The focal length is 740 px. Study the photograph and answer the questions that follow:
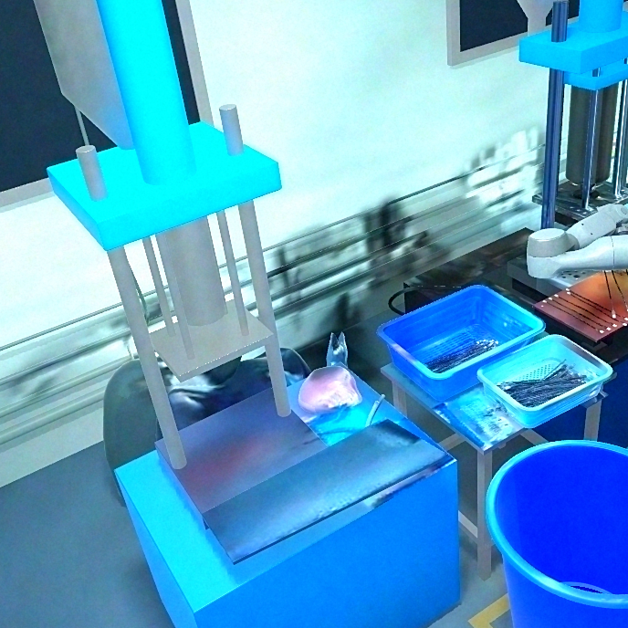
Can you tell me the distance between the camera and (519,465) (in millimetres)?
2081

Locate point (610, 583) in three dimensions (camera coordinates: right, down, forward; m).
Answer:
(0.928, 0.843, 2.329)

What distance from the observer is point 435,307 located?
2486 mm

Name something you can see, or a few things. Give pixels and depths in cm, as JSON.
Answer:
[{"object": "blue basket", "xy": [446, 329], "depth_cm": 254.0}]

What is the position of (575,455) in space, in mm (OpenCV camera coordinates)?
(747, 405, 2118)

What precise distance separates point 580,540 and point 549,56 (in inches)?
57.89

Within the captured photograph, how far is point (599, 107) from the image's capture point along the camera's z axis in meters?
2.309

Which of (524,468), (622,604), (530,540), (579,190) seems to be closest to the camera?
(622,604)

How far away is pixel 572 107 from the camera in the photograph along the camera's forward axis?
2.366 metres

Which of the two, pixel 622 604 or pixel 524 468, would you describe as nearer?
pixel 622 604

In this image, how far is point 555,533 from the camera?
7.483ft

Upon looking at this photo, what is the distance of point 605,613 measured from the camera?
5.775ft

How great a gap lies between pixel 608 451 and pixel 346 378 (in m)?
0.785

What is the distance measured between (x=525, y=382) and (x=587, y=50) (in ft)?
3.196

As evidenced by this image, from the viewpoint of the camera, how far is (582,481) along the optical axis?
2164 millimetres

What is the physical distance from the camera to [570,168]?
2468 mm

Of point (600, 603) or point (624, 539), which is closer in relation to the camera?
point (600, 603)

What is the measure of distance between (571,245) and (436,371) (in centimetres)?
62.4
